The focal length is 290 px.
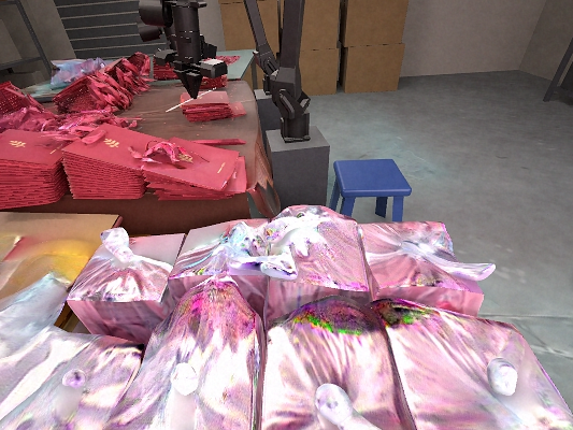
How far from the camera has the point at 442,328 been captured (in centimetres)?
34.9

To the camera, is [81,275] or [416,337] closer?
[416,337]

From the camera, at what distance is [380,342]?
347mm

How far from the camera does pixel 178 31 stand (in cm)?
63.7

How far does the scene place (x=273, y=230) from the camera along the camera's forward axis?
0.448m

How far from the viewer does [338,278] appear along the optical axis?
409 millimetres

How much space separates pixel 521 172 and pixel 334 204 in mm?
1061

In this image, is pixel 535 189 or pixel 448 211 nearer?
pixel 448 211

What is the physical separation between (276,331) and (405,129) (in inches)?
82.99

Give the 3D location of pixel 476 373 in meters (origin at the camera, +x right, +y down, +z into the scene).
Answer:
(0.194, 0.163, 0.316)

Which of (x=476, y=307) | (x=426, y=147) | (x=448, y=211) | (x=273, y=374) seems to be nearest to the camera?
(x=273, y=374)

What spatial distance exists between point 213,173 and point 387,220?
0.983 metres

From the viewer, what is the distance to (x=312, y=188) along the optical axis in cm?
76.7

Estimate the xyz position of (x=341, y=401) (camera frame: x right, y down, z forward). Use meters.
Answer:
(0.051, 0.179, 0.285)

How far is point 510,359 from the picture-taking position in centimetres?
31.9

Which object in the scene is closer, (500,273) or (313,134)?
(313,134)

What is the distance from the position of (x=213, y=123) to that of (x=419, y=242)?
67.0 centimetres

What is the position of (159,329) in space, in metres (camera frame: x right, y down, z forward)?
(-0.161, 0.145, 0.357)

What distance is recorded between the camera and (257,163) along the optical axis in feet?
2.124

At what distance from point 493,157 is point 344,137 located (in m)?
0.861

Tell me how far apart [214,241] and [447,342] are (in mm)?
332

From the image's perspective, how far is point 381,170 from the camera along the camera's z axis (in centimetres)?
109.4

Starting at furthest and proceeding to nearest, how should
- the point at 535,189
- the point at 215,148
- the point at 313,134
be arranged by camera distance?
1. the point at 535,189
2. the point at 313,134
3. the point at 215,148
